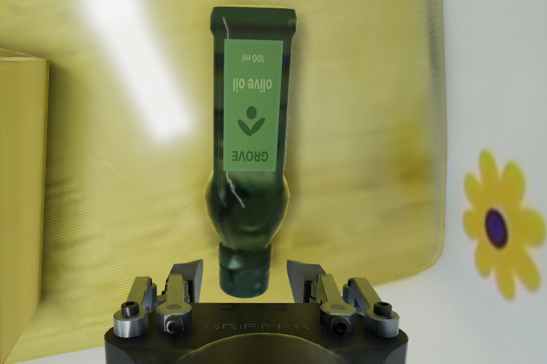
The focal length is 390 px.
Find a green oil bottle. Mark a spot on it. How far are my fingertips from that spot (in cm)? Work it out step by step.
Where the fingertips would meet: pixel (245, 264), depth ≈ 23.7 cm
Green oil bottle: pixel (238, 174), depth ≈ 19.6 cm
Ahead = object depth - fingertip depth = 19.6 - 23.7 = -4.1 cm
Right of the fingertips ≈ -0.4 cm
Down from the fingertips ≈ -4.8 cm
Distance = √(ahead² + right² + down²) = √((-4.1)² + (-0.4)² + (-4.8)²) = 6.3 cm
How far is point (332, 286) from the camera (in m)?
0.146
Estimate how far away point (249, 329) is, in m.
0.123
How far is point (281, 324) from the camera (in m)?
0.127
